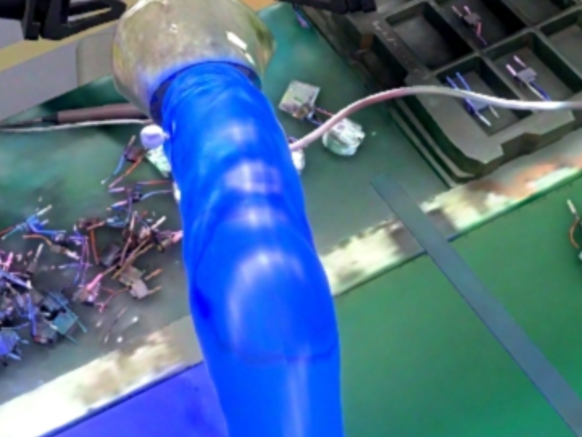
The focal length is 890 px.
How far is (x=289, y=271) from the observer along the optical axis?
61.5 cm

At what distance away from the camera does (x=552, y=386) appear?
845 mm

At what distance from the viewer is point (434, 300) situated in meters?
0.899

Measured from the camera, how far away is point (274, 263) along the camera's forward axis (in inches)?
24.19

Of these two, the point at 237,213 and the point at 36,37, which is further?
the point at 36,37

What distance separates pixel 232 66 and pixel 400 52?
1.016 ft

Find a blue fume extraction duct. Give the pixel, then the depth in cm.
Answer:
(224, 62), 74.8 cm

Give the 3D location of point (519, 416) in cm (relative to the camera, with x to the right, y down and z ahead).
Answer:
(20.5, 17.9, 84.1)

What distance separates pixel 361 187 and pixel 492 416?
0.270 metres

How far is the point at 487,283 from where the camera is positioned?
2.992ft

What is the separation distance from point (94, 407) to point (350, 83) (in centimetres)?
47.6

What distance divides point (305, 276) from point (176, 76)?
22.8 cm

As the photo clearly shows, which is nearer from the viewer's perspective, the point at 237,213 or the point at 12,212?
the point at 237,213

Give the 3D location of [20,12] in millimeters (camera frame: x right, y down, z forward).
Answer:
(-264, -202, 836)

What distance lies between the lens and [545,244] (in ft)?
3.077

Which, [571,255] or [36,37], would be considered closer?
[36,37]

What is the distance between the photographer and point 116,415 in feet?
2.689

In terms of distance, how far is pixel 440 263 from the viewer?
0.907 meters
